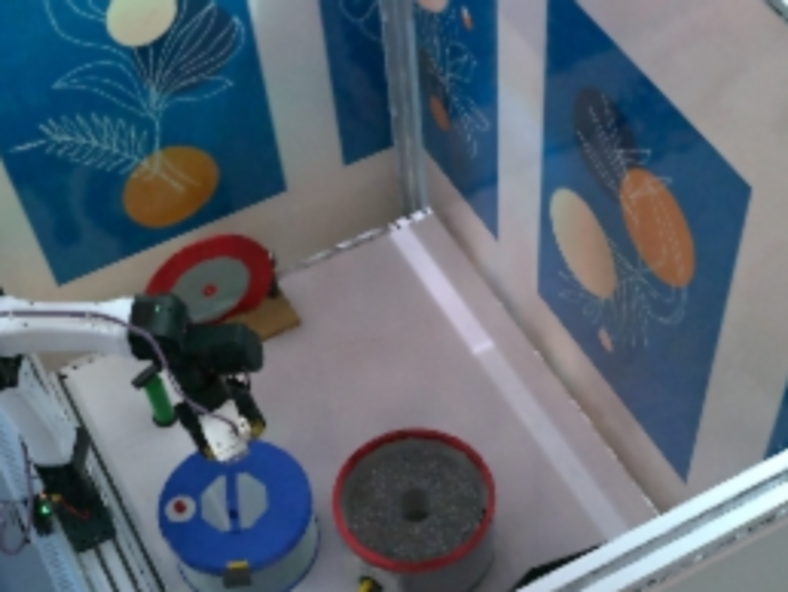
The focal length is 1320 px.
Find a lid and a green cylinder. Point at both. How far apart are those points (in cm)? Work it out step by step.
Lid: pixel (276, 495), depth ≈ 193.5 cm
Green cylinder: pixel (148, 386), depth ≈ 208.6 cm
Difference across the image ≈ 27.8 cm
Depth difference = 208.6 − 193.5 = 15.1 cm
Total distance = √(difference across the image² + depth difference²) = √(27.8² + 15.1²) = 31.6 cm
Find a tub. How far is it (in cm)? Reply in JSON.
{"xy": [258, 581], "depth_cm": 192.3}
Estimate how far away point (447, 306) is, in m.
2.28
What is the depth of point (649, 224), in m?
1.66
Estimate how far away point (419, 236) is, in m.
2.37
